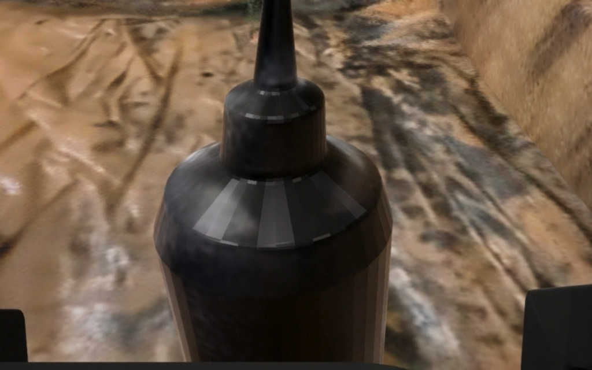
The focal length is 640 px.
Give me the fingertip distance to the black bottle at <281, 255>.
2.4 cm
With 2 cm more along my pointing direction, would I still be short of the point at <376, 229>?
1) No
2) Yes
2)
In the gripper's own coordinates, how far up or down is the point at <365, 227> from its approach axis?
Up by 1.0 cm
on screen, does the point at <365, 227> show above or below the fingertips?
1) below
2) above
2)
